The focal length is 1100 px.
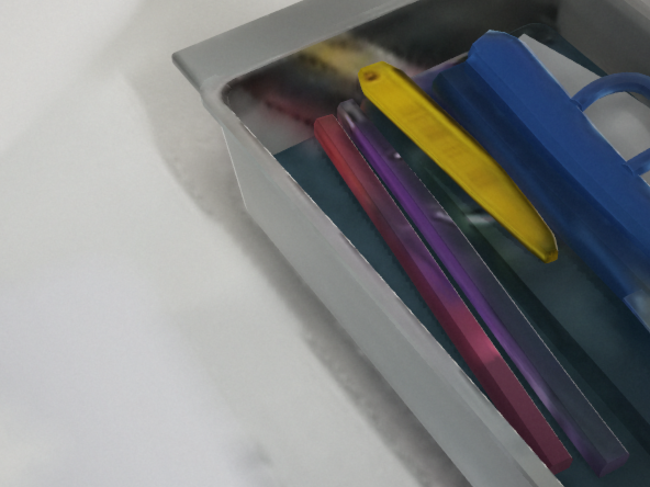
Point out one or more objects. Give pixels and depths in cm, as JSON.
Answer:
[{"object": "blue thread snips", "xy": [620, 240], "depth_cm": 26.5}, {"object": "yellow utility knife", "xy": [496, 182], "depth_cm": 28.5}, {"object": "red pencil", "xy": [515, 412], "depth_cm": 25.0}]

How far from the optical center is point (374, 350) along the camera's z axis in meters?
0.272

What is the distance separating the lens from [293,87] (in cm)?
30.0

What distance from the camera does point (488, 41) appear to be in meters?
0.304

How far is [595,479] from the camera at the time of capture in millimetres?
246

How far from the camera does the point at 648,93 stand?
11.40 inches

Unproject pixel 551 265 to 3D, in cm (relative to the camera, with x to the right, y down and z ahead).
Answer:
(5.7, 0.6, 27.7)

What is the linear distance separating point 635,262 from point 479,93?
68 millimetres

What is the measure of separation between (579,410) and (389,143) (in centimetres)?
9.2

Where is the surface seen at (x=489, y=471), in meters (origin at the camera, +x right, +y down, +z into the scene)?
(0.036, 0.050, 0.243)

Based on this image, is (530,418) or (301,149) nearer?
(530,418)

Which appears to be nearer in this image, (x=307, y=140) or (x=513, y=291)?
(x=513, y=291)

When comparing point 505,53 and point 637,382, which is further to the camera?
point 505,53

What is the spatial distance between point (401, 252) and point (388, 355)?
0.028 meters

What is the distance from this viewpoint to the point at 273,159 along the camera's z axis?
0.885 ft

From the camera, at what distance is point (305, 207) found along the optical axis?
26.0 cm

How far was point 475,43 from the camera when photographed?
0.304 meters

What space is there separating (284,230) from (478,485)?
0.270ft
